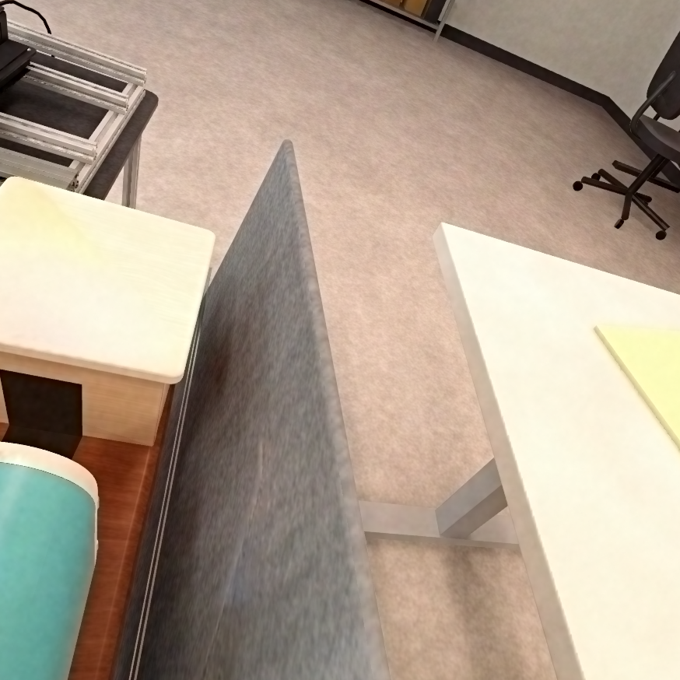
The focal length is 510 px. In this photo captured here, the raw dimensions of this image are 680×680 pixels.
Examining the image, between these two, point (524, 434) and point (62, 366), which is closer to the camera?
point (62, 366)

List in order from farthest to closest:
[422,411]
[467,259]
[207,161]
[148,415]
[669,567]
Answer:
[207,161], [422,411], [467,259], [669,567], [148,415]

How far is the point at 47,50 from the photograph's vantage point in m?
0.710

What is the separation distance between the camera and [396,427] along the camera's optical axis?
1361 millimetres

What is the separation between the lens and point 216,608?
1.008ft

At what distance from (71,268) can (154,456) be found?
145 millimetres

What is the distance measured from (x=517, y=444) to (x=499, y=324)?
0.159m

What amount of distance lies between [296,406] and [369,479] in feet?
3.172

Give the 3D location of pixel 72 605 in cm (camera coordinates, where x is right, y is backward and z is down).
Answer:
(-11.2, -21.5, 11.1)

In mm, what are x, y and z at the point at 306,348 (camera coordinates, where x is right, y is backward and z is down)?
(-21, -321, 6)

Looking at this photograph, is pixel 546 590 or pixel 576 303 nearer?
pixel 546 590

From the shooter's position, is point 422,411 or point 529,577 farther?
point 422,411

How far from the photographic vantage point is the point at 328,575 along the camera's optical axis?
0.239 meters

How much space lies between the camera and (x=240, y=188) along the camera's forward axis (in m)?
1.847

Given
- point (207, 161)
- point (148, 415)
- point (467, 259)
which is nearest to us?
point (148, 415)

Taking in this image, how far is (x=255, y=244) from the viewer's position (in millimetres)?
466

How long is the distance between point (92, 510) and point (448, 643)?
1.027 meters

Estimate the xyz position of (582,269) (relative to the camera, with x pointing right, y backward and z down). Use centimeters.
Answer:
(35.2, -72.6, -10.2)

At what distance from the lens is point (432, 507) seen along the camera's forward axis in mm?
1232

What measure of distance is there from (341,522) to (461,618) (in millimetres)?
1008

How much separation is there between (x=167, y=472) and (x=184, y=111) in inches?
76.85

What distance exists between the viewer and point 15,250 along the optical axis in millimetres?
331

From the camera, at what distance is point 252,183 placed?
1.897m
